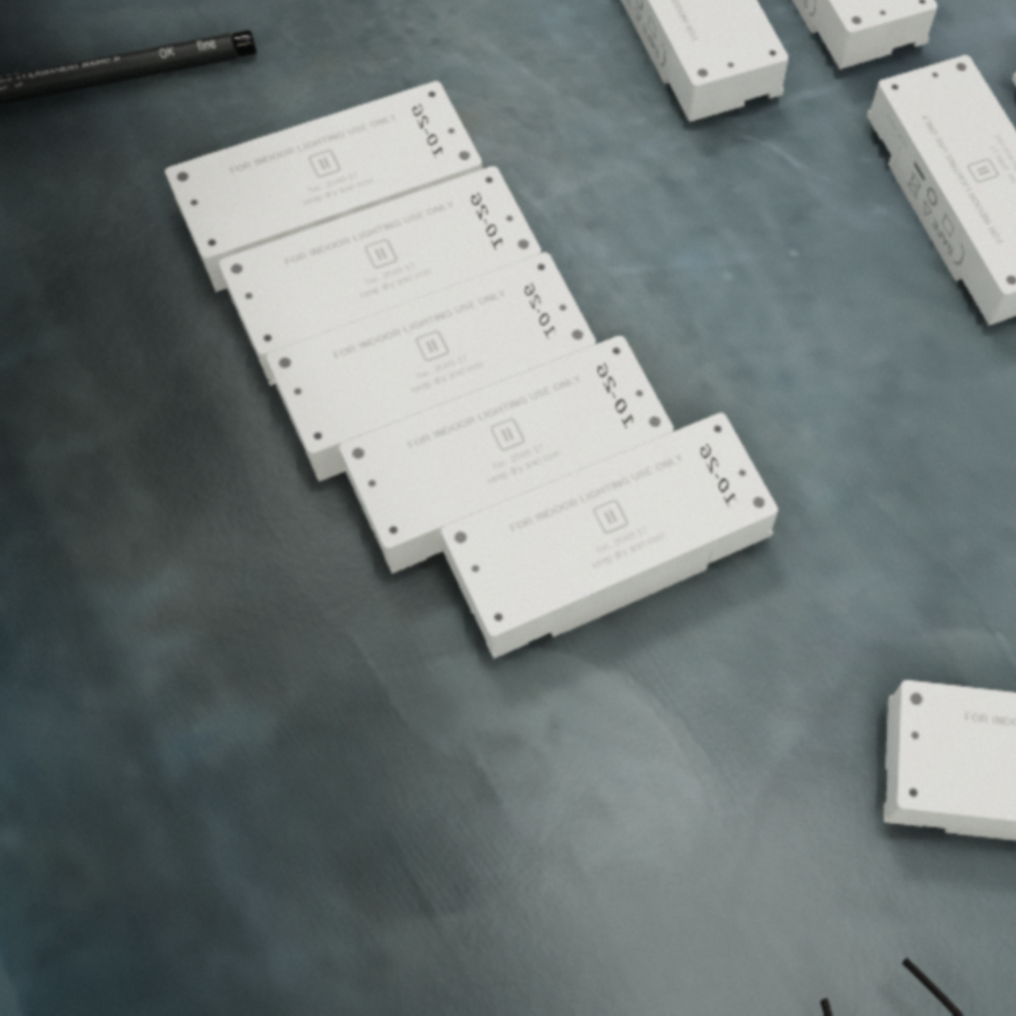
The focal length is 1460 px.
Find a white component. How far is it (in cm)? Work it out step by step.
Position in the image: (696, 58)
Edges: (652, 62), (760, 6)
Span in the image = √((760 − 652)² + (62 − 6)²) = 122 px
True span ≈ 4.4 cm
Depth = focal length × true span ÷ span in the image = 1460 × 4.4 ÷ 122 = 52.7 cm
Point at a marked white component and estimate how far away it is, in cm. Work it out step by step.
Position in the image: (296, 162)
Edges: (189, 231), (456, 114)
Span in the image = √((456 − 189)² + (231 − 114)²) = 292 px
True span ≈ 9.5 cm
Depth = focal length × true span ÷ span in the image = 1460 × 9.5 ÷ 292 = 47.5 cm
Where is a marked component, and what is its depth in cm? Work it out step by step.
Position in the image: (499, 307)
Edges: (290, 419), (571, 294)
Span in the image = √((571 − 290)² + (419 − 294)²) = 308 px
True span ≈ 9.5 cm
Depth = focal length × true span ÷ span in the image = 1460 × 9.5 ÷ 308 = 45.0 cm
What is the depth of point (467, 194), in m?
0.478
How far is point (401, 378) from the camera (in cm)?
44.8
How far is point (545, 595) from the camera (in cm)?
42.4
